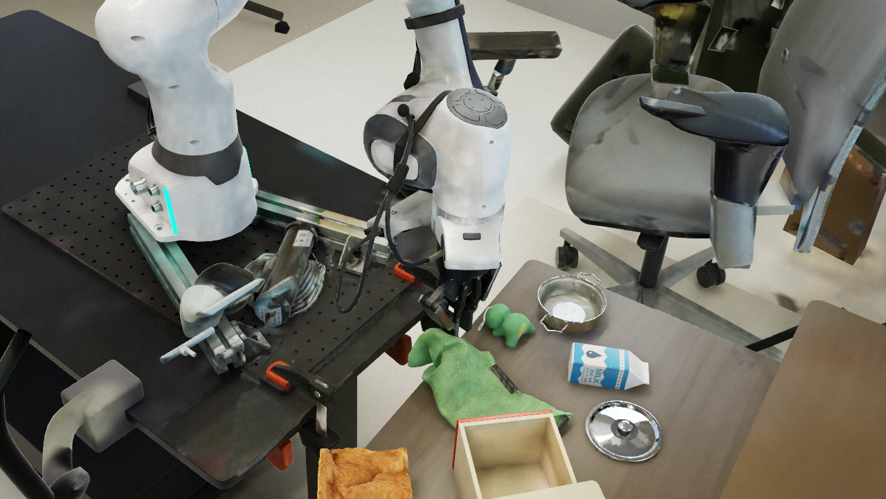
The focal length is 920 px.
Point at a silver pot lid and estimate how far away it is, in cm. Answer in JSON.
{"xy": [633, 443], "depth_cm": 115.9}
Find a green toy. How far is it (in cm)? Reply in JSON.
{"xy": [502, 321], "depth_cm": 129.1}
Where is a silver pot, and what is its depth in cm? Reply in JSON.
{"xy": [564, 305], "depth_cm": 135.3}
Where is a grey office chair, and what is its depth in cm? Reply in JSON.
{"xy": [689, 131], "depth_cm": 159.2}
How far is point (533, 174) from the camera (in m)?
2.895
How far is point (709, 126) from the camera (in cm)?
159.3
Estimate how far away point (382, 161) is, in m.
1.079
